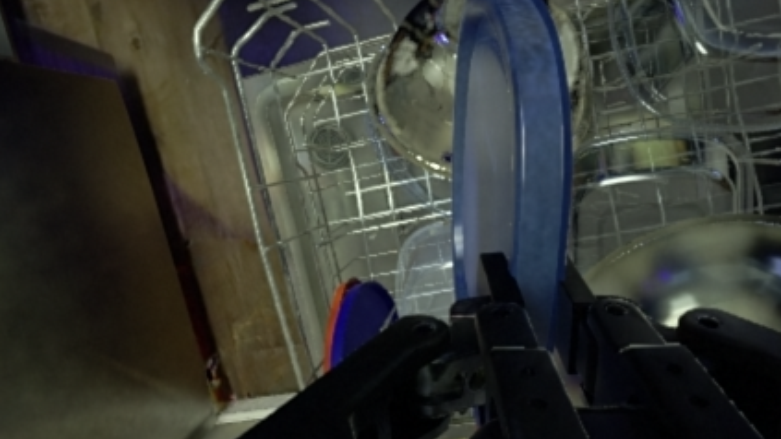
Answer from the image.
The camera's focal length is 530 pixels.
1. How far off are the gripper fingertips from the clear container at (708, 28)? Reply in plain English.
approx 30.8cm
